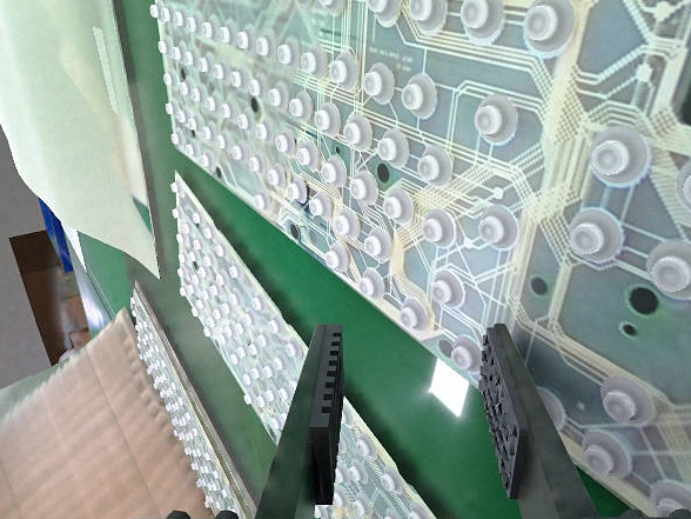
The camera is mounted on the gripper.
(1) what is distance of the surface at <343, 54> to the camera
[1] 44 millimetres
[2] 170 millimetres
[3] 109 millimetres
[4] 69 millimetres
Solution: 2
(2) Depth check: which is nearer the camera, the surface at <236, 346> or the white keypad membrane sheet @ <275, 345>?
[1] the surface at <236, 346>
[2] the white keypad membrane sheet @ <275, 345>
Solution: 2
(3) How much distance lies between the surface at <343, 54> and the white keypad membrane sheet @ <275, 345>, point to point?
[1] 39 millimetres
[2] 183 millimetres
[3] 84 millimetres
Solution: 2
